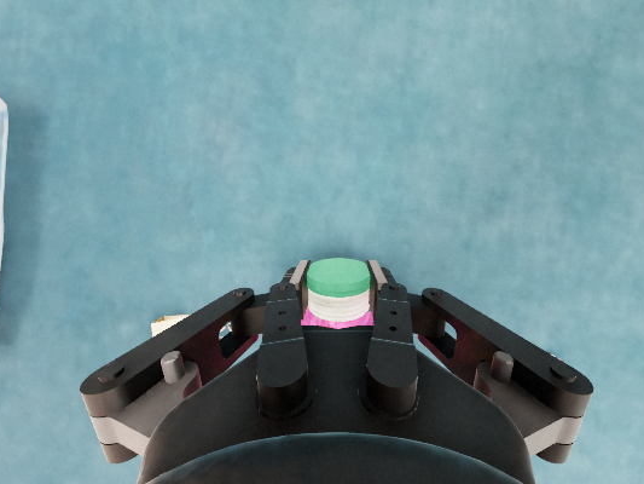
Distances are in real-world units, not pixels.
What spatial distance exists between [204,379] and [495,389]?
9.6 centimetres

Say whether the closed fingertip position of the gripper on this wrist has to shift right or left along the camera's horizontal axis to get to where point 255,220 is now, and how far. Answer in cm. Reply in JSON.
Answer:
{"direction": "left", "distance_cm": 6.0}

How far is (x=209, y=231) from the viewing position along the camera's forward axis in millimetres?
182

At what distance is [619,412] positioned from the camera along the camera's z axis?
0.161 meters

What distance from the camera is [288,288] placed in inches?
4.41

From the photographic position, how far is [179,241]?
185mm

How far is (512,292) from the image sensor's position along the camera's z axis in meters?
0.164

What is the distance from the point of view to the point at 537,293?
0.532 feet

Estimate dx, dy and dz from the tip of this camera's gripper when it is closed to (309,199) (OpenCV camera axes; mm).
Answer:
(-19, -55, 23)

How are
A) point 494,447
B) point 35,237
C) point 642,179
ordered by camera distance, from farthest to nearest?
point 35,237 > point 642,179 > point 494,447

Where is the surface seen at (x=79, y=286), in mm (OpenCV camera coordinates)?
(-183, 34, 194)

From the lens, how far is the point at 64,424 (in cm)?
20.2

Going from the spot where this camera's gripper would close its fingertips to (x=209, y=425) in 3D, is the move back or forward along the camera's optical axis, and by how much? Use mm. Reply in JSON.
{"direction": "back", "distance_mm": 98}

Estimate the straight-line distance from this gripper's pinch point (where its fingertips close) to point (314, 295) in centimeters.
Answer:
2.5

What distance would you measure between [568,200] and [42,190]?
392 mm

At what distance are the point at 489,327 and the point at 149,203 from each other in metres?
0.224

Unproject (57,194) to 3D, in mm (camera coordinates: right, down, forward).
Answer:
(-195, -35, 191)

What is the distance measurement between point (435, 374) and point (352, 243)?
11.7cm

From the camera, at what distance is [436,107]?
0.530 ft

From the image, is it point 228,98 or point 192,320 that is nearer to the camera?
point 192,320

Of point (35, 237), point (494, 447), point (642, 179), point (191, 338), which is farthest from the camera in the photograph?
point (35, 237)

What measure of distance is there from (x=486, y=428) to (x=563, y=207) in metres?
0.194

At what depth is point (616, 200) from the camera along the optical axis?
6.02 inches

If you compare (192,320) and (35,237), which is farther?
(35,237)

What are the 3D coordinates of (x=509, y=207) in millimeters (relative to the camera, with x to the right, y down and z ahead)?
(141, -25, 161)

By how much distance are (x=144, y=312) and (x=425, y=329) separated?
203 mm
